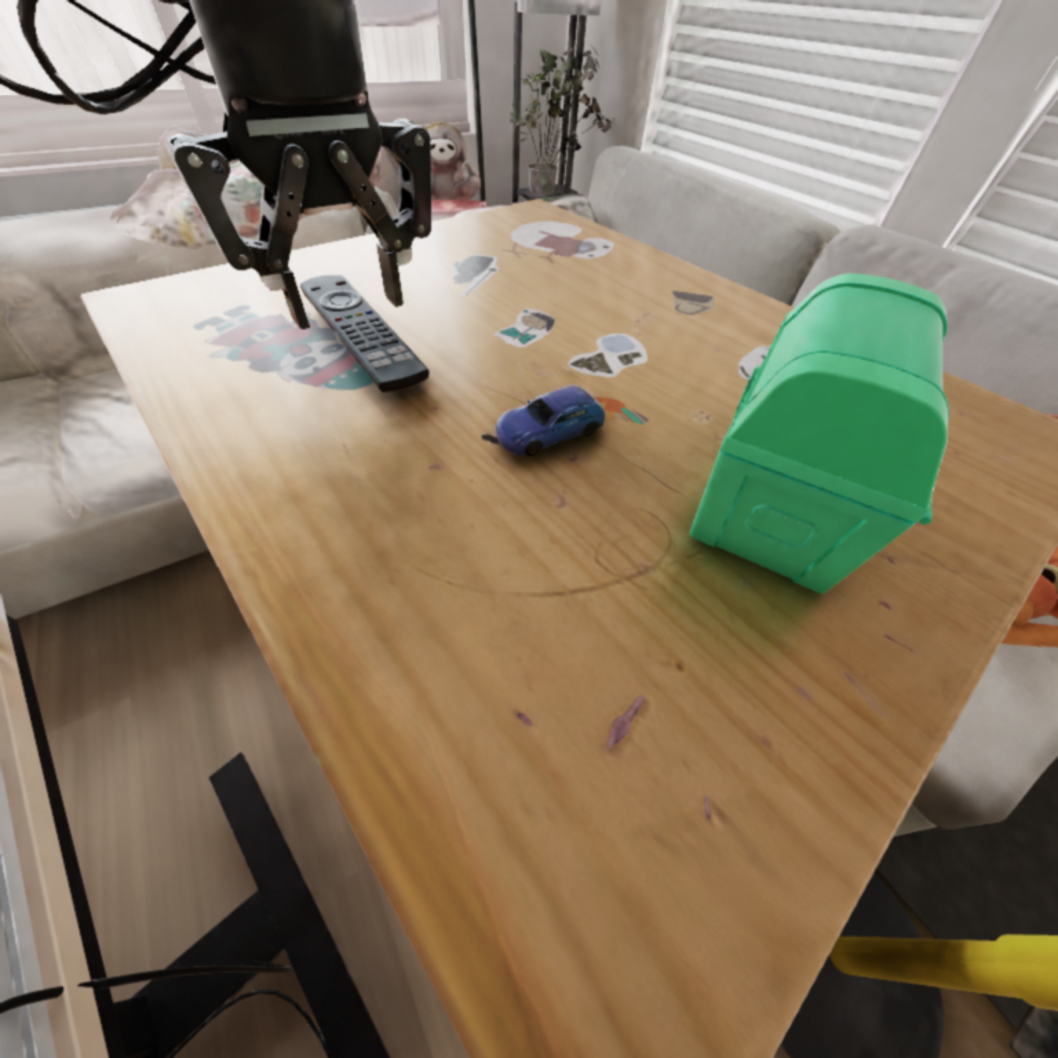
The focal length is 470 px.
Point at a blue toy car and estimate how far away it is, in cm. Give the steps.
Location: (535, 423)
Edges: (497, 439), (599, 403)
Size in pixels = sqrt((599 - 497)**2 + (439 - 403)**2) = 108 px
Actual size ~ 6.6 cm
Depth = focal length * actual size / size in pixels = 470 * 6.6 / 108 = 28.7 cm
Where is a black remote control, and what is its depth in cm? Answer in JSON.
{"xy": [404, 371], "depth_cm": 31.1}
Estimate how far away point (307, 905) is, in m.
0.798
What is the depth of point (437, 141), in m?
1.552
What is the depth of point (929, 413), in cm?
16.4
